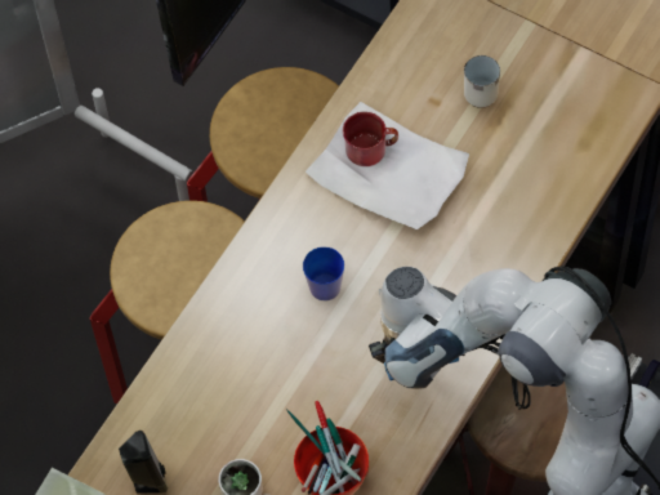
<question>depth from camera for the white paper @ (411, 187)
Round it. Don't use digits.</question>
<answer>four hundred sixty-six centimetres</answer>
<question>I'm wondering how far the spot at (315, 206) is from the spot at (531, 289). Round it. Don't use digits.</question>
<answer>eighty-eight centimetres</answer>
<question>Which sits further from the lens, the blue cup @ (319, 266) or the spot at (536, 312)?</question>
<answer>the blue cup @ (319, 266)</answer>
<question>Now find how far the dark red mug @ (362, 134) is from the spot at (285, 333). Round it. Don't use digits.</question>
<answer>forty-seven centimetres</answer>
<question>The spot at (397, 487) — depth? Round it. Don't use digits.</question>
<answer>four hundred thirty-eight centimetres</answer>
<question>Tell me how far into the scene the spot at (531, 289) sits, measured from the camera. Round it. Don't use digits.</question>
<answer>three hundred eighty-eight centimetres</answer>
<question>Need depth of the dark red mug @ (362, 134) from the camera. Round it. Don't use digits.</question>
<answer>four hundred seventy-three centimetres</answer>
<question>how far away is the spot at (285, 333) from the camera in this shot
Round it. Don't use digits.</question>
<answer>four hundred fifty-four centimetres</answer>
